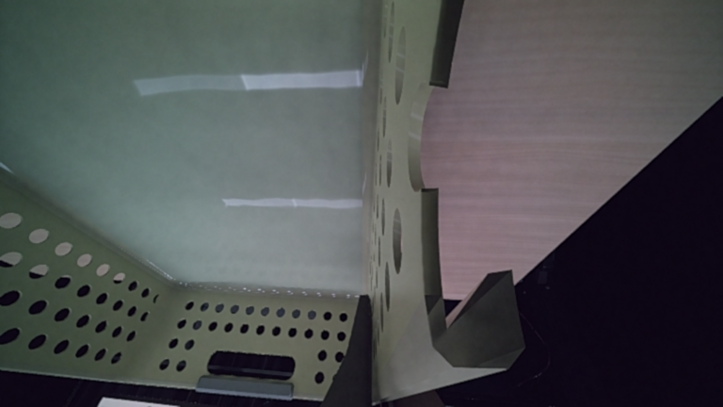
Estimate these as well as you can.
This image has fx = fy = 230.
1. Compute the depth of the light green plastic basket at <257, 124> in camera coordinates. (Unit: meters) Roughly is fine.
~0.09 meters
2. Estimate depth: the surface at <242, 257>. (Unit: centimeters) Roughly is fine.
~18 centimeters
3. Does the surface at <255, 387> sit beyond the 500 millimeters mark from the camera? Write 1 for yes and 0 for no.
0
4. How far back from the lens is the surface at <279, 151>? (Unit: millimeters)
~101 millimeters
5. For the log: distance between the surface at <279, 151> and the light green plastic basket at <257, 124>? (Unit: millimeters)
~13 millimeters
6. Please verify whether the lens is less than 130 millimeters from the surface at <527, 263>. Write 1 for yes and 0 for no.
0
